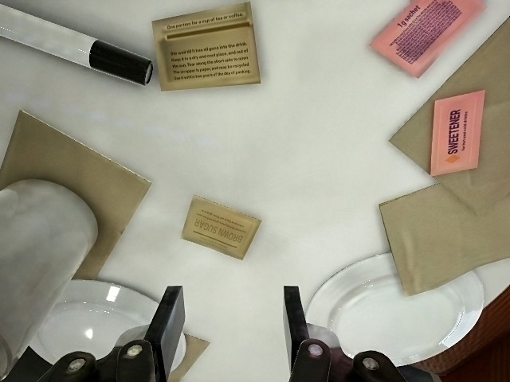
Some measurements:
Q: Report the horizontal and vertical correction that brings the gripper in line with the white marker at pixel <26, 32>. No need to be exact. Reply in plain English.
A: 13 centimetres left and 14 centimetres up should do it.
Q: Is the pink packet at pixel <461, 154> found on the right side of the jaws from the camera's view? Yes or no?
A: Yes.
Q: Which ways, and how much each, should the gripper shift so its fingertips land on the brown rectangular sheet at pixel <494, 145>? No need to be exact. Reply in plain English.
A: Travel 20 centimetres right, 6 centimetres up and 10 centimetres forward.
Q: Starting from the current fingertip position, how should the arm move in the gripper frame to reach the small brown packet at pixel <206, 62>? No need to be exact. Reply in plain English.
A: Looks like 2 centimetres left, 12 centimetres up and 9 centimetres forward.
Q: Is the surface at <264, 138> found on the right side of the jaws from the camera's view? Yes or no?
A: Yes.
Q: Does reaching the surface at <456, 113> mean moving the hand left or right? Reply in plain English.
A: Right for the surface at <456, 113>.
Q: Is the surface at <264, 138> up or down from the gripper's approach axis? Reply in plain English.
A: In the gripper frame, pointing straight at the surface at <264, 138> requires the gripper to move up.
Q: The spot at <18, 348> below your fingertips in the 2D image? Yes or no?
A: Yes.
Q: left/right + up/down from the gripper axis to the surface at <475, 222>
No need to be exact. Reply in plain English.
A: The alignment correction needed for the surface at <475, 222> in the gripper's own frame is 21 centimetres right and 1 centimetre down.
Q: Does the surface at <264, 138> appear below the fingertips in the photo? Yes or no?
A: No.
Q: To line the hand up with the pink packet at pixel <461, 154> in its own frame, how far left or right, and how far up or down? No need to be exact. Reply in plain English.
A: The alignment correction needed for the pink packet at pixel <461, 154> in the gripper frame is 17 centimetres right and 5 centimetres up.
